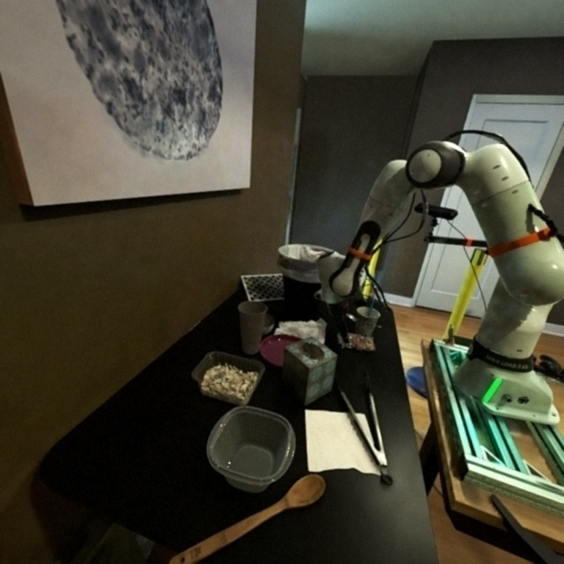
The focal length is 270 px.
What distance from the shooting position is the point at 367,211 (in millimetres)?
785

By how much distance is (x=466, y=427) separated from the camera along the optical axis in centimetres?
64.1

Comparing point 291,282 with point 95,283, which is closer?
point 95,283

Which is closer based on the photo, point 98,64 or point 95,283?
point 98,64

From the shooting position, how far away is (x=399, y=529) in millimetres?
513

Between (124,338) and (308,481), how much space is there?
59.1 cm

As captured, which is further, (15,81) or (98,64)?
(98,64)

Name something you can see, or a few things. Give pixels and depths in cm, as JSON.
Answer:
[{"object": "wooden spoon", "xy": [308, 485], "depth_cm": 56.5}, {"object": "flat white napkin", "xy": [334, 441], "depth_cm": 66.9}, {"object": "clear candy package", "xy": [360, 344], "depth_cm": 104.1}, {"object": "tall plastic cup", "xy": [251, 334], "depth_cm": 91.2}, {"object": "empty clear plastic container", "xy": [269, 435], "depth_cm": 63.5}]

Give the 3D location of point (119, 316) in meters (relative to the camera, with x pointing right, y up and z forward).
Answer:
(-0.436, -0.094, 0.728)

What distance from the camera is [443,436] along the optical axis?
0.649 metres

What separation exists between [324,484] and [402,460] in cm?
21.1

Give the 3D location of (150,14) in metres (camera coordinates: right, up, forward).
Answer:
(-0.292, 0.597, 0.605)

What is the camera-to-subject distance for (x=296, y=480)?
0.579m

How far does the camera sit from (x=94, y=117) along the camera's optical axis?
52.9 cm

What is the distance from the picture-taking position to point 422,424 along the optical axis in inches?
64.39

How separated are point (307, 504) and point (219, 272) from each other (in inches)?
35.58

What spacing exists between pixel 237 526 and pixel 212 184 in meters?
0.938

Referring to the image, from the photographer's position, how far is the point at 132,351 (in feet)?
2.619
